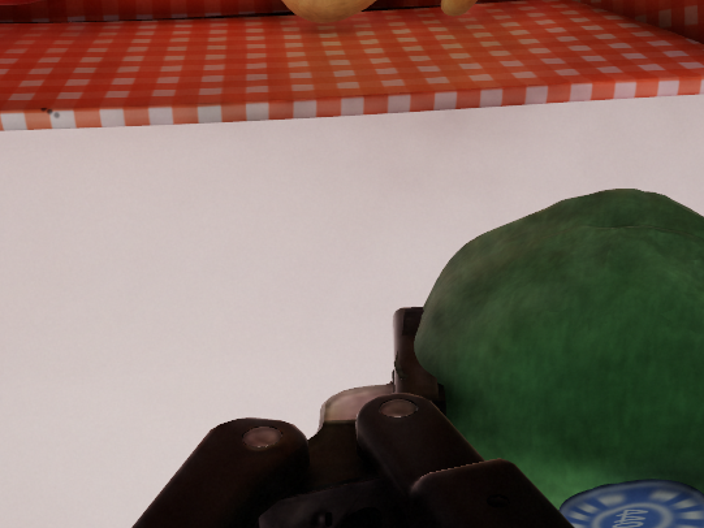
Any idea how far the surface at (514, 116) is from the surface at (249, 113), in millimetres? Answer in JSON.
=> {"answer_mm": 137}
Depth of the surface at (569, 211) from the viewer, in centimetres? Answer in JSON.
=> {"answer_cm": 14.7}
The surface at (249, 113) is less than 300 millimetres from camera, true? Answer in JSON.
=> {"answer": true}
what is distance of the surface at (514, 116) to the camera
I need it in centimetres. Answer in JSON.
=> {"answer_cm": 31.2}
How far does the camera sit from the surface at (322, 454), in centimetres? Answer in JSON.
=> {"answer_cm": 12.4}
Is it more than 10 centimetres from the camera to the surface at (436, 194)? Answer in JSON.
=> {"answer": true}
